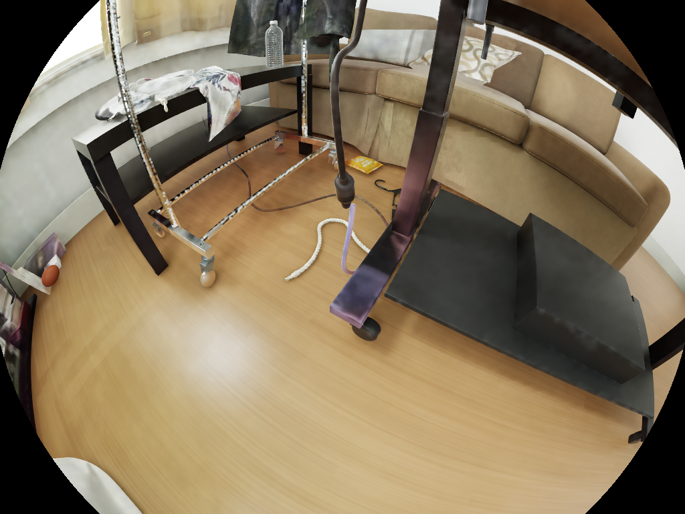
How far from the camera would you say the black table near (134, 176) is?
59.6 cm

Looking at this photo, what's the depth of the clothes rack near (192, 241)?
55.3 cm

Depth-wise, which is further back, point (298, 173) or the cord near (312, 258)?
Point (298, 173)

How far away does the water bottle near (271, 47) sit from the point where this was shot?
64.1 cm

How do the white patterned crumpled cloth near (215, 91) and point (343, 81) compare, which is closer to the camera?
The white patterned crumpled cloth near (215, 91)

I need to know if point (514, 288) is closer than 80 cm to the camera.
Yes

